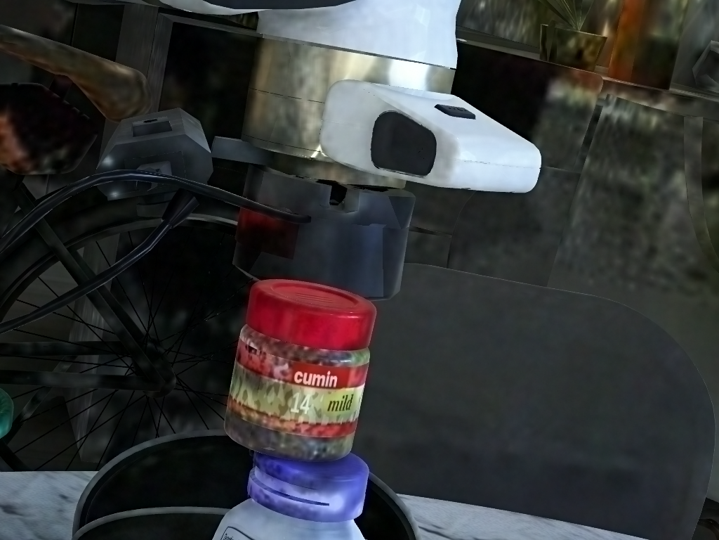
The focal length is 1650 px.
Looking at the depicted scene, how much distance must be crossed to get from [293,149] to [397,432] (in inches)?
33.94

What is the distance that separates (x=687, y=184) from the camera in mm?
2039

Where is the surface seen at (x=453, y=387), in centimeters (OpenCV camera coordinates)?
(8.7, 10.8, 152.6)

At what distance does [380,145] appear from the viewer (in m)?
0.67

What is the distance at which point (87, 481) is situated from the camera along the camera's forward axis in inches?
35.57

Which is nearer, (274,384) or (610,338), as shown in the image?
(274,384)

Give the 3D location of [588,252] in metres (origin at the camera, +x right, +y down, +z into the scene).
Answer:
(0.298, -0.023, 2.158)

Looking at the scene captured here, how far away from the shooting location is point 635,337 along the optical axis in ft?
5.01

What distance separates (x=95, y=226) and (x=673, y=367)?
1286 mm

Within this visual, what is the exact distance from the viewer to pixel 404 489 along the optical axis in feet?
5.01

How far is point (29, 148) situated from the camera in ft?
8.01

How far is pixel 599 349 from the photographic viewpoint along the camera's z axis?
1.53 m

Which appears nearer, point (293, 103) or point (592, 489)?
point (293, 103)

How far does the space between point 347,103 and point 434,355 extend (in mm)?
862

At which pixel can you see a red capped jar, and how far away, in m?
(276, 385), 0.549 m

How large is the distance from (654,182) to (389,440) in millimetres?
707

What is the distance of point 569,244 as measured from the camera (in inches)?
86.05

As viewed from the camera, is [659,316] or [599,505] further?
[659,316]
